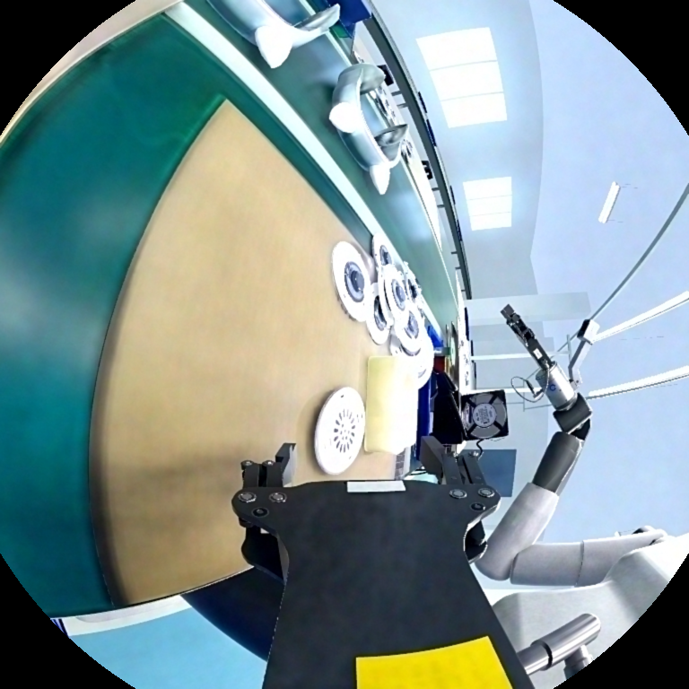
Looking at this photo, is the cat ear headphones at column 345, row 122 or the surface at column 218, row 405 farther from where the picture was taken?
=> The cat ear headphones at column 345, row 122.
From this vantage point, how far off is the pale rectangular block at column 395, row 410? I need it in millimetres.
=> 315 millimetres.
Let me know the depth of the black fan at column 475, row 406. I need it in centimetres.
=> 63.1 centimetres.
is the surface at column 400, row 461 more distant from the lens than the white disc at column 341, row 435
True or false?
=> True.
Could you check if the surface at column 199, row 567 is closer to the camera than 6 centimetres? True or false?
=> False.
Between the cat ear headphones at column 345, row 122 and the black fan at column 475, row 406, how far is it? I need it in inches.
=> 25.8 inches.
